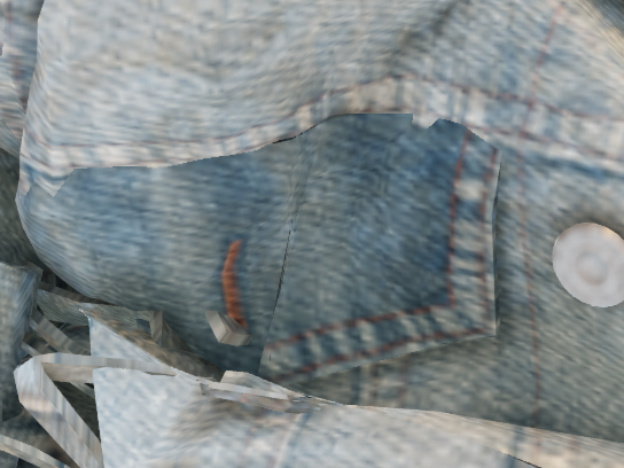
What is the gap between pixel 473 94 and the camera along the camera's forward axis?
0.269 meters

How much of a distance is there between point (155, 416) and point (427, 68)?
0.089m

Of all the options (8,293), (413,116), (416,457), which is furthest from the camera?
(8,293)

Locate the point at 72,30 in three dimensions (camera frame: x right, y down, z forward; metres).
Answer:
(-0.045, -0.039, 0.261)

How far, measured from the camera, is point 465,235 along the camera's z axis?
0.275 m

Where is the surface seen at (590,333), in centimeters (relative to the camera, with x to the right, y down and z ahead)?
(5.6, 2.0, 27.4)

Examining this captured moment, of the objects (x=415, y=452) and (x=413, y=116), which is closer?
(x=415, y=452)

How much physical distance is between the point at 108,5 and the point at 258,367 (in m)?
0.088

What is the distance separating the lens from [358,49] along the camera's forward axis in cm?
27.4

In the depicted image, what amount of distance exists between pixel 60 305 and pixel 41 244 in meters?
0.021

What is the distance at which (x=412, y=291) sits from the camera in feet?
0.942

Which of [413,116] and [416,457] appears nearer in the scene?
[416,457]

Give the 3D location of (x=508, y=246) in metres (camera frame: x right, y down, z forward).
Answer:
(0.039, 0.002, 0.274)

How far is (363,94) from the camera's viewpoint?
0.280m

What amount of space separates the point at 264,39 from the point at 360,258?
0.175 feet

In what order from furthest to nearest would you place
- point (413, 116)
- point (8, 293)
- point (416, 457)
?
1. point (8, 293)
2. point (413, 116)
3. point (416, 457)

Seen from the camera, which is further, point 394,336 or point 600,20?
point 394,336

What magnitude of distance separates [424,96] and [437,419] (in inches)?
2.61

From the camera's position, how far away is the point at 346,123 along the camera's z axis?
281mm

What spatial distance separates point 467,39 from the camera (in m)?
0.270

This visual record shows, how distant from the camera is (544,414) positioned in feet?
0.952

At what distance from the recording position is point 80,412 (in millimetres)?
314
